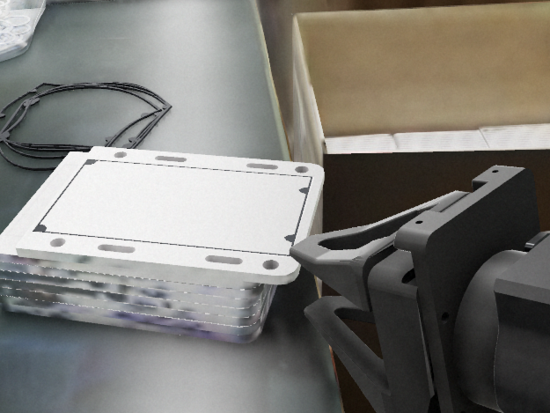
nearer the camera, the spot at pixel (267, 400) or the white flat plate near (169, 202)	The spot at pixel (267, 400).
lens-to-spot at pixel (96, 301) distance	15.7 inches.
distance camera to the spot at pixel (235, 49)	28.0 inches.
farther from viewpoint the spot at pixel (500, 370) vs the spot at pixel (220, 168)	The spot at pixel (220, 168).
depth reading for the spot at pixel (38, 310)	16.2 inches.
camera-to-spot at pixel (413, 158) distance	32.3 inches.
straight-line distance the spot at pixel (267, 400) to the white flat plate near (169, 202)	4.8 inches.
